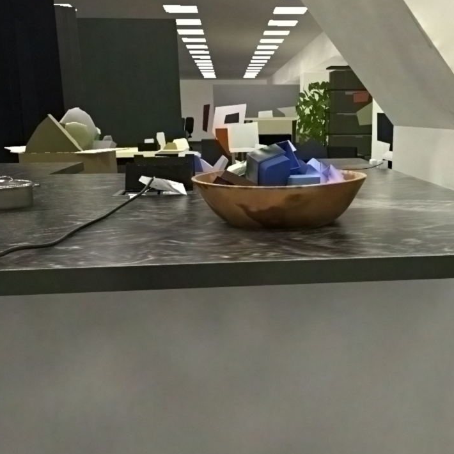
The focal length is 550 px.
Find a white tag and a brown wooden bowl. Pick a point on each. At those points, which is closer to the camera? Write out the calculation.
White tag: pixel (178, 187), depth ≈ 149.4 cm
Brown wooden bowl: pixel (259, 215), depth ≈ 99.7 cm
Compare the depths: 99.7 < 149.4
Closer: brown wooden bowl
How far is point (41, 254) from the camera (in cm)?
86.9
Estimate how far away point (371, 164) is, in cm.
230.1
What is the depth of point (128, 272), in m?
0.803
